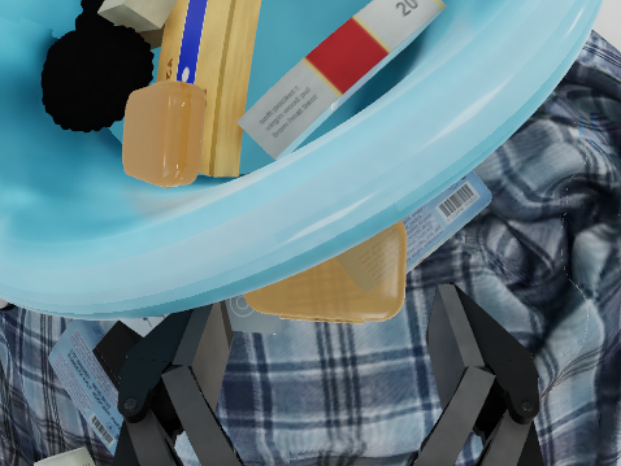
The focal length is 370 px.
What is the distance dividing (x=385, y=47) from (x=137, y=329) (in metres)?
0.154

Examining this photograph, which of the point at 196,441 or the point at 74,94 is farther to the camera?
the point at 74,94

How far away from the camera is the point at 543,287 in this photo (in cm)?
14.2

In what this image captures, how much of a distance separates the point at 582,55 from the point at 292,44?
0.510 feet

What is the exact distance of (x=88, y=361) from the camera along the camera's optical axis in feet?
0.555

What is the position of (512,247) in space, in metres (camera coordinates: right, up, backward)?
(0.096, -0.006, -0.158)

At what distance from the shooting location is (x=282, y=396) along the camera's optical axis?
0.167m

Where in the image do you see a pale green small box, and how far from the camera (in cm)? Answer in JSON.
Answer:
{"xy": [147, 5], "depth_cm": 14.7}

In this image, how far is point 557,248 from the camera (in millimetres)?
146

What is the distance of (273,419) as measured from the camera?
16.6 cm

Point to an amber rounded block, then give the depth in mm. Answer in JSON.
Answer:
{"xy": [165, 130], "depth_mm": 125}

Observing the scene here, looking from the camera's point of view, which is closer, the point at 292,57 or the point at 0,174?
the point at 0,174

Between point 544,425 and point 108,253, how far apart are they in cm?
19.7

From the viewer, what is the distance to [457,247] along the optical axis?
0.164 m

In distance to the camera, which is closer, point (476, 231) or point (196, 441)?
point (196, 441)

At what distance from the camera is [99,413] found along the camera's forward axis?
0.536 ft

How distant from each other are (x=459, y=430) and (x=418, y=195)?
0.184 feet

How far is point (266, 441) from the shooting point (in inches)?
6.46

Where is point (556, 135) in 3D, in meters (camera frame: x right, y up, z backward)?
(0.106, 0.044, -0.132)
